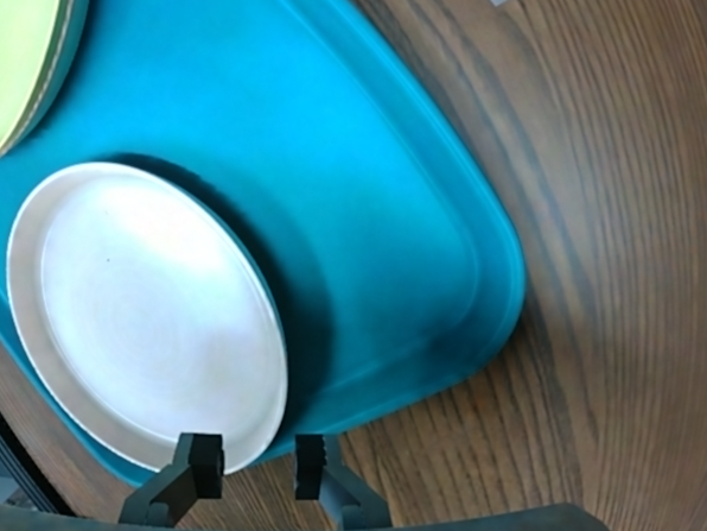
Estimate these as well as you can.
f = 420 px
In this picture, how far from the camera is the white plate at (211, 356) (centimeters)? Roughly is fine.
20 cm
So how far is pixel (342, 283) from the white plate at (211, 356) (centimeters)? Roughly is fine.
8 cm
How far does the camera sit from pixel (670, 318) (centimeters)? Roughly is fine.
15 cm
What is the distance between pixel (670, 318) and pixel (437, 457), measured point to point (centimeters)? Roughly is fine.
14 cm
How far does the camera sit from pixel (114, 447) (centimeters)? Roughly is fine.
22 cm
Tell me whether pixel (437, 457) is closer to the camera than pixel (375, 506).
no
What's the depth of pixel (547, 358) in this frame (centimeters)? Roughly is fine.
17 cm
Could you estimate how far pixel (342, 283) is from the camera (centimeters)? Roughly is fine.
18 cm
